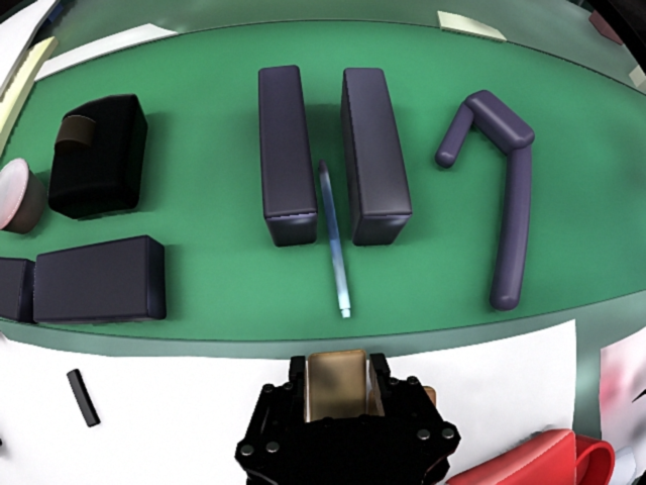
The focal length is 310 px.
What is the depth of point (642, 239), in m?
0.258
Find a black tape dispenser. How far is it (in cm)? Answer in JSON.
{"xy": [114, 171], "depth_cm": 21.1}
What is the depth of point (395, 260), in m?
0.244
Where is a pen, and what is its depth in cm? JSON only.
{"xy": [337, 270], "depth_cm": 23.2}
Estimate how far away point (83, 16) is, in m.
0.362
